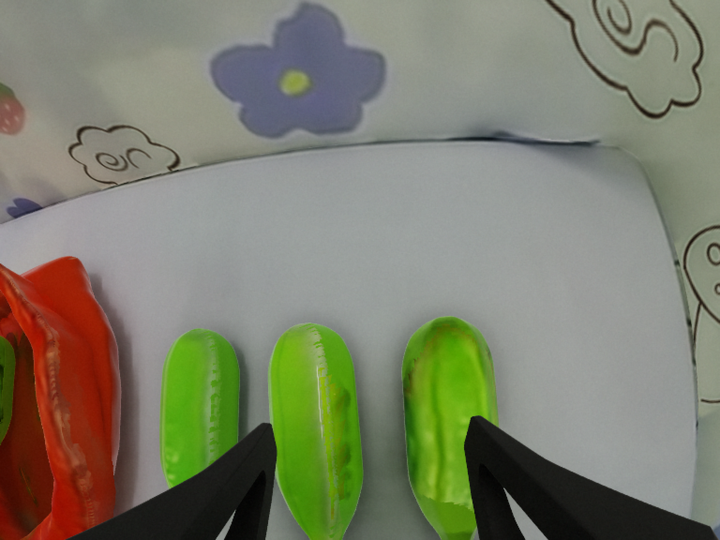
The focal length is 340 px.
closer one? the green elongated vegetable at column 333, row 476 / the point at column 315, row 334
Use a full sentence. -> From the camera's viewpoint, the closer of the green elongated vegetable at column 333, row 476 and the point at column 315, row 334 is the green elongated vegetable at column 333, row 476.
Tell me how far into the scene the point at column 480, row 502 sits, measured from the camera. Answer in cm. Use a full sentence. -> From where the picture was taken, the point at column 480, row 502 is about 7.6 cm away.
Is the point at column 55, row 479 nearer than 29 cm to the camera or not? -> yep
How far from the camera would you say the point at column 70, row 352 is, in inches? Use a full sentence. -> The distance between the lens and the point at column 70, row 352 is 6.1 in.
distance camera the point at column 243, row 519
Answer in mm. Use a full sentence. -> Looking through the camera, the point at column 243, row 519 is about 73 mm away.
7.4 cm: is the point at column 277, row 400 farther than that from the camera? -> yep
